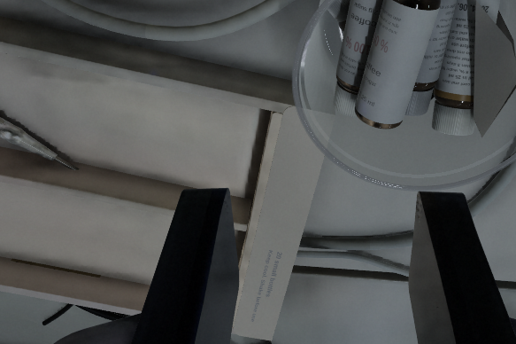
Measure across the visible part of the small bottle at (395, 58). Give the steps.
True size ~ 2.3 cm
Edges: (370, 51), (421, 65)
Apparent size = sqrt((421 - 370)**2 + (65 - 51)**2) = 53 px
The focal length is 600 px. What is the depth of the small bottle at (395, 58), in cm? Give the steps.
Distance = focal length * true size / apparent size = 600 * 2.3 / 53 = 26.0 cm
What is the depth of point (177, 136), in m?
0.362
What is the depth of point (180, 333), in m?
0.069
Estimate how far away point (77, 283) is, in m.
0.412
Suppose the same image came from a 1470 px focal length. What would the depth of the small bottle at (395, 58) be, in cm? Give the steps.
Distance = focal length * true size / apparent size = 1470 * 2.3 / 53 = 63.8 cm
